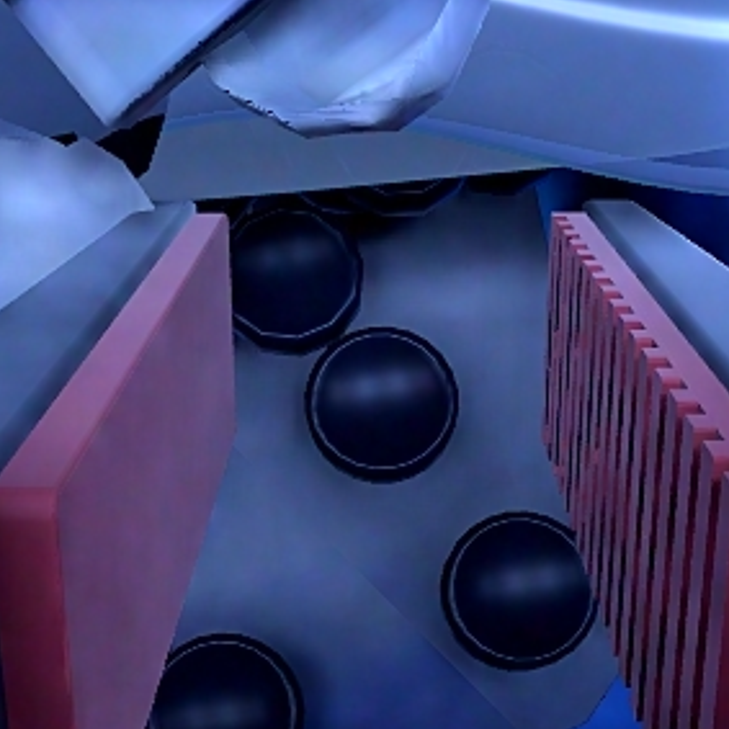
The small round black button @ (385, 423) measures 1.6 centimeters across.
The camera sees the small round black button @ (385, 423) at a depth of 14.4 centimeters.
